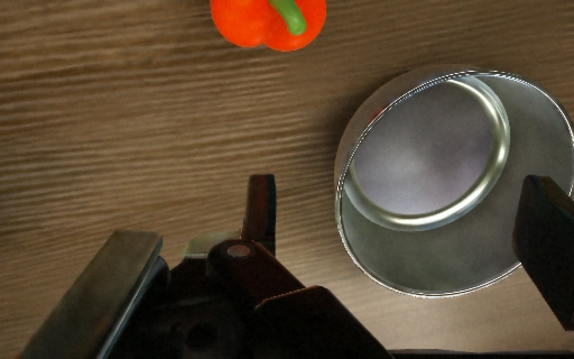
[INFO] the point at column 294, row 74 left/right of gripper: left
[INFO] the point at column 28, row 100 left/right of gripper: left
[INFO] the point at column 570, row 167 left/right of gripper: right
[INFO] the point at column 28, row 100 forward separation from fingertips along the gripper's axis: 13.0 cm
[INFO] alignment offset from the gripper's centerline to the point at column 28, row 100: 14.5 cm to the left; 1.1 cm down
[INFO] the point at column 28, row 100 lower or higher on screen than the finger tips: higher
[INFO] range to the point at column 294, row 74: 31.0 cm
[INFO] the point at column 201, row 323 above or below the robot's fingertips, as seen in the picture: below
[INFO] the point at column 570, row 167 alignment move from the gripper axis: 10.7 cm to the right; 4.3 cm down
